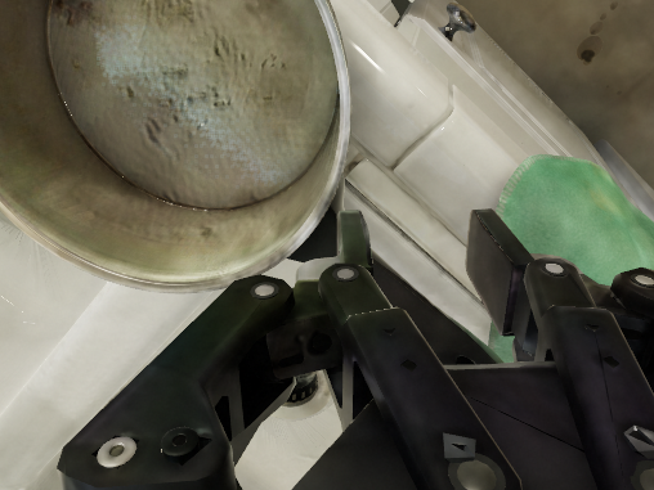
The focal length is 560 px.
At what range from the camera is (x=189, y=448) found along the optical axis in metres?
0.079

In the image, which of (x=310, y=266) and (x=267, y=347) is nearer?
(x=267, y=347)

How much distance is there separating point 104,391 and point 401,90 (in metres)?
0.306

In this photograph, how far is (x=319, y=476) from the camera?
0.266 ft

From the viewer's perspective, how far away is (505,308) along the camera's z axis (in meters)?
0.141

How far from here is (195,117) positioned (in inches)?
9.96

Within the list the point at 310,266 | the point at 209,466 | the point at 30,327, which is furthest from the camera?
the point at 30,327

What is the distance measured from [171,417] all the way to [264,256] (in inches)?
5.36

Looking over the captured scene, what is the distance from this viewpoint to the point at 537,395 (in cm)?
9.4

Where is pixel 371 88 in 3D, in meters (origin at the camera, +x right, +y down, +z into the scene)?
(0.019, -0.066, 0.232)

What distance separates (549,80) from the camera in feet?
3.497

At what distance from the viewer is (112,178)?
0.271 m

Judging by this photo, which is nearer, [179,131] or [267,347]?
[267,347]

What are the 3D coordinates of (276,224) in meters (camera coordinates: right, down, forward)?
(-0.022, -0.009, 0.238)

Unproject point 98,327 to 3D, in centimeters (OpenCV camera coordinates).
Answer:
(-14.9, 5.4, 36.9)

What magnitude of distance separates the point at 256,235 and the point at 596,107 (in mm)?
1039

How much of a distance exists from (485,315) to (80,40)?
228mm

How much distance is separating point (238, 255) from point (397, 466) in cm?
16.4

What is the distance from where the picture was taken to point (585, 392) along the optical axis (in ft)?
0.279

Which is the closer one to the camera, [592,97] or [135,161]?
[135,161]

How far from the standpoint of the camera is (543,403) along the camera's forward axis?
9.2cm

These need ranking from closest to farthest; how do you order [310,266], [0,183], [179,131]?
[310,266], [0,183], [179,131]

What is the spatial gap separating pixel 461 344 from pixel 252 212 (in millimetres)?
112
